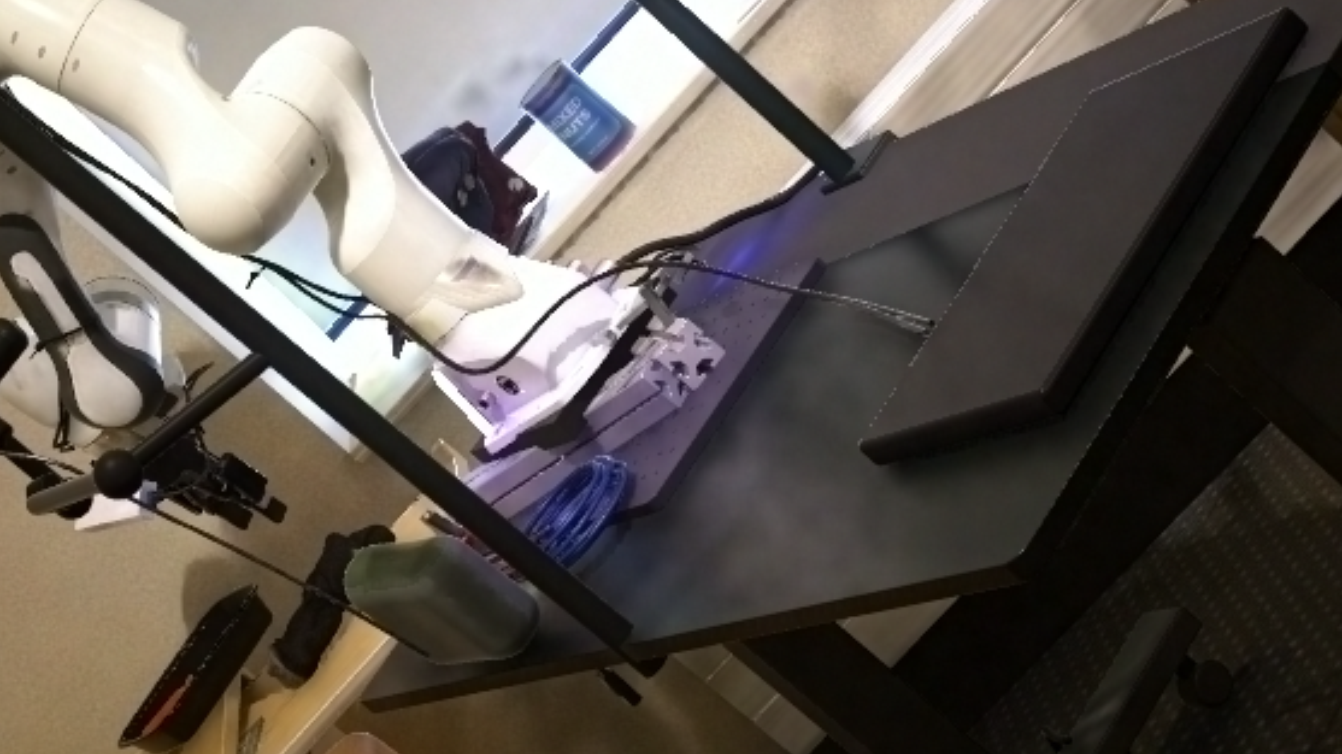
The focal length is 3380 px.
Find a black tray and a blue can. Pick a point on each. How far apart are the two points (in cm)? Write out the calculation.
Black tray: at (234, 634), depth ≈ 374.8 cm
Blue can: at (557, 112), depth ≈ 381.0 cm
Offset in the image plane ≈ 68.4 cm
Depth offset = 381.0 - 374.8 = 6.2 cm
Total distance = √(offset in the image plane² + depth offset²) = √(68.4² + 6.2²) = 68.7 cm
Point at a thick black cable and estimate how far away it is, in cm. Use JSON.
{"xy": [661, 246], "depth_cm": 314.8}
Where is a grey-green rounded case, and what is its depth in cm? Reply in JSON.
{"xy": [444, 588], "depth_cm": 284.2}
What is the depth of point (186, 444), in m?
3.516
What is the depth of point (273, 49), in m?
3.105
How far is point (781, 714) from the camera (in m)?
3.873
